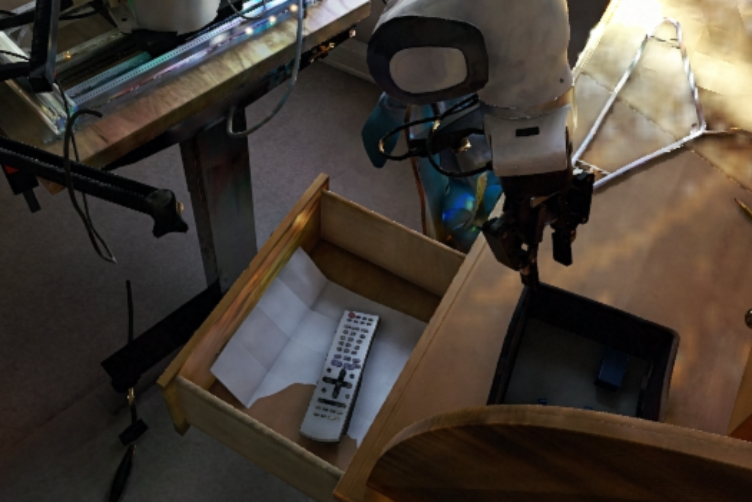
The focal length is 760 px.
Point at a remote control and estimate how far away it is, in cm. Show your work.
Location: (315, 425)
Edges: (322, 370), (360, 384)
Size in pixels = √((360 − 322)² + (384 − 370)²) = 40 px
Real size ≈ 5.2 cm
Depth = focal length × real size ÷ size in pixels = 760 × 5.2 ÷ 40 = 98.8 cm
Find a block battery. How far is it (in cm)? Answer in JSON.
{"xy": [608, 363], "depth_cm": 82.7}
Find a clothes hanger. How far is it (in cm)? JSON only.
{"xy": [686, 62], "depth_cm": 116.2}
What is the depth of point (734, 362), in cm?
85.1
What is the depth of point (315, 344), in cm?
101.7
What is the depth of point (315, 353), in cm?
100.9
